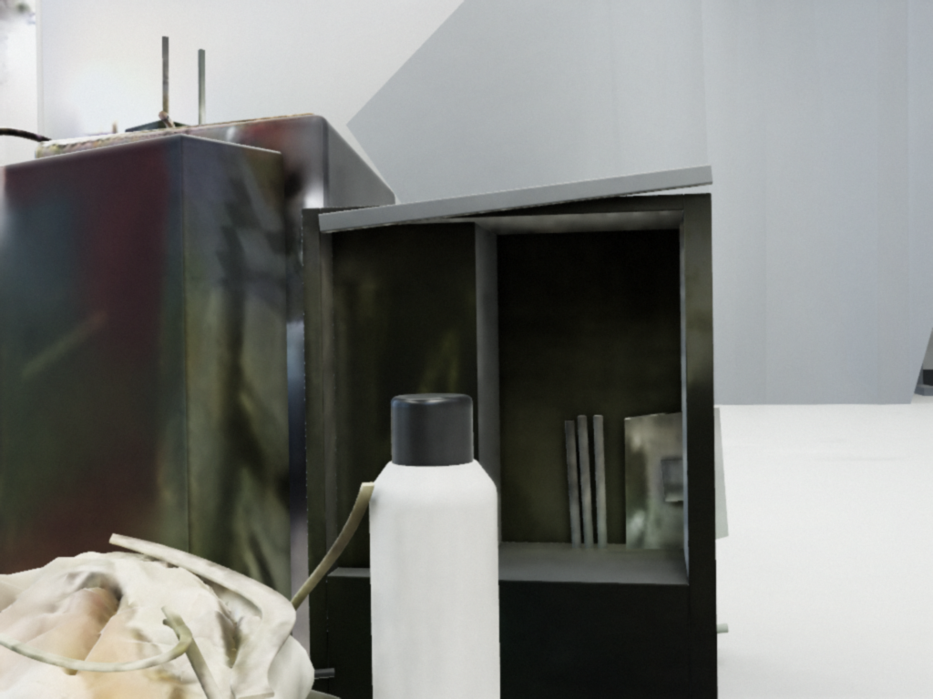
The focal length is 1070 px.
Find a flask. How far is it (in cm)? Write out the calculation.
Location: (415, 522)
Opposite edges: (370, 547), (497, 545)
Apparent size = √((497 - 370)² + (547 - 545)²) = 127 px
True size ≈ 7.5 cm
Depth = focal length · true size / apparent size = 1070 · 7.5 / 127 = 63.2 cm
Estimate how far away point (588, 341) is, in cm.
95.3
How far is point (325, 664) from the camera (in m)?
0.84
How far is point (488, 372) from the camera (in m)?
0.91
